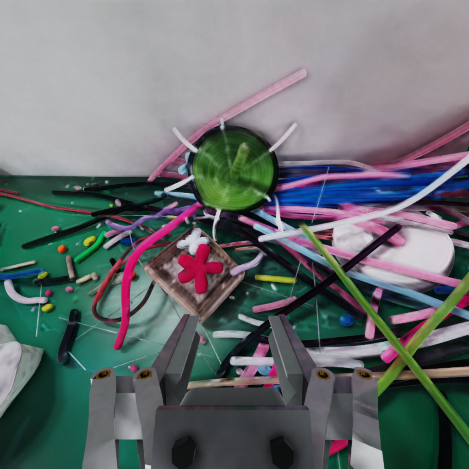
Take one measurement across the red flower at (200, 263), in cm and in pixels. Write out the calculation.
Real size ~ 4.0 cm
Edge pixels: (186, 282), (209, 253)
Apparent size = sqrt((209 - 186)**2 + (282 - 253)**2) = 37 px
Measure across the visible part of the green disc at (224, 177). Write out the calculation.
Real size ~ 12.6 cm
Edge pixels: (178, 171), (276, 185)
Apparent size = sqrt((276 - 178)**2 + (185 - 171)**2) = 99 px
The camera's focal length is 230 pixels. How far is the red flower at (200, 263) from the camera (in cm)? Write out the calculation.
Distance = focal length * real size / apparent size = 230 * 4.0 / 37 = 24.9 cm
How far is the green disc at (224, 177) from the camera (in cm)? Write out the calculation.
Distance = focal length * real size / apparent size = 230 * 12.6 / 99 = 29.3 cm
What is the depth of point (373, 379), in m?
0.099
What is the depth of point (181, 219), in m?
0.272
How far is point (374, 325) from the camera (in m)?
0.223
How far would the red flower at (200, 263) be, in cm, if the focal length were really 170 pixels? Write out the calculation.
Distance = focal length * real size / apparent size = 170 * 4.0 / 37 = 18.4 cm
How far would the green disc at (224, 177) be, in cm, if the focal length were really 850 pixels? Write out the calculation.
Distance = focal length * real size / apparent size = 850 * 12.6 / 99 = 108.2 cm
